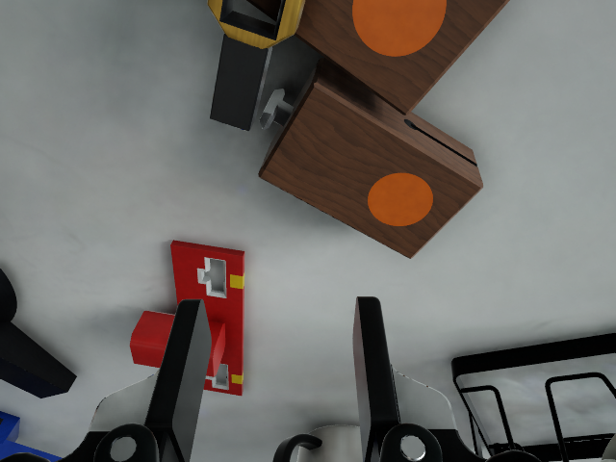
Is it the case that the point at 376,379 is closer to the camera than the short bar at pixel 226,349?
=> Yes
Next: the black wire cup rack at pixel 602,342 or the point at 331,357, which is closer to the camera?
=> That would be the black wire cup rack at pixel 602,342.
Quick one: depth of the point at 291,259 in inches?
=> About 10.9 in.
depth from camera for the point at 93,12
(Unit: inches)
=> Roughly 8.0 in.
the depth at the point at 470,84 in inches?
=> That's 7.9 in.
How far away does the block at pixel 400,171 sit from the point where this was shot in inches?
=> 7.7 in, roughly.
Find the depth of the point at 601,92. (Unit: inches)
=> 7.7 in.
